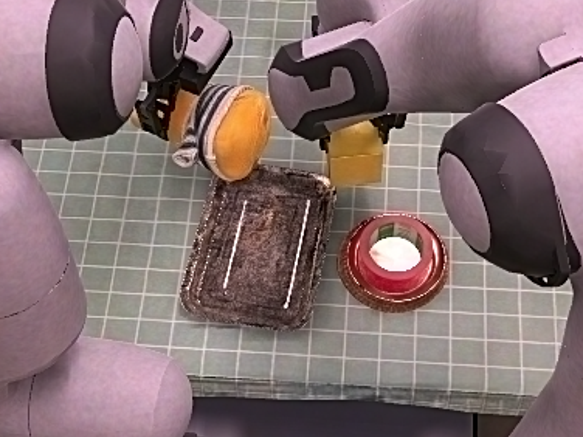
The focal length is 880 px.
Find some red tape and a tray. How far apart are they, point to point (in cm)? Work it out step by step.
Red tape: pixel (414, 230), depth ~ 121.9 cm
Tray: pixel (233, 284), depth ~ 124.3 cm
Offset in the image plane ~ 26.3 cm
Depth offset = 124.3 - 121.9 = 2.4 cm
Distance = sqrt(offset in the image plane**2 + depth offset**2) = sqrt(26.3**2 + 2.4**2) = 26.4 cm
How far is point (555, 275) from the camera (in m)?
0.541
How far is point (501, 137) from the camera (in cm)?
51.6
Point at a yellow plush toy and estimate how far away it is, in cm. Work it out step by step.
Position in the image: (217, 127)
Opposite edges: (207, 168), (232, 85)
Size in pixels = sqrt((232 - 207)**2 + (168 - 85)**2) = 87 px
True size ~ 11.8 cm
Depth = focal length * true size / size in pixels = 880 * 11.8 / 87 = 119.4 cm
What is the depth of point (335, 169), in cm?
117.6
